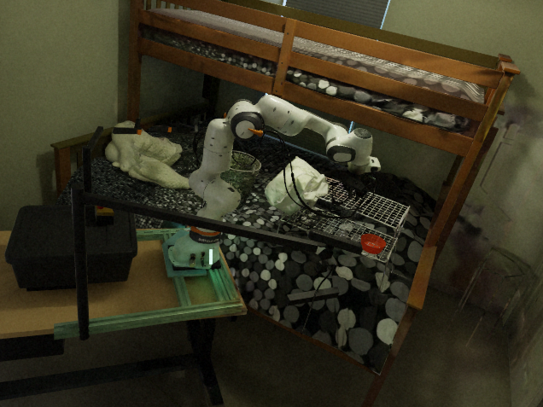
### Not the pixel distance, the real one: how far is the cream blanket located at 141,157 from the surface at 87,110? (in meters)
about 0.46 m

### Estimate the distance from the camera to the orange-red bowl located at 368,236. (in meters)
about 2.01 m

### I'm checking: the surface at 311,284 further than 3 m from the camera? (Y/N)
N

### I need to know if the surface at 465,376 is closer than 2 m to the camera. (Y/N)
N

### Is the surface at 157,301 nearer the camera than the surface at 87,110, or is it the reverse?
the surface at 157,301

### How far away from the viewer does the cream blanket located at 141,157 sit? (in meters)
about 2.58 m

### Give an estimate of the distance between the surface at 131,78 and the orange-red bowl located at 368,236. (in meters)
about 1.78 m

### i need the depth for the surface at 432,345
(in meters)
about 2.83 m

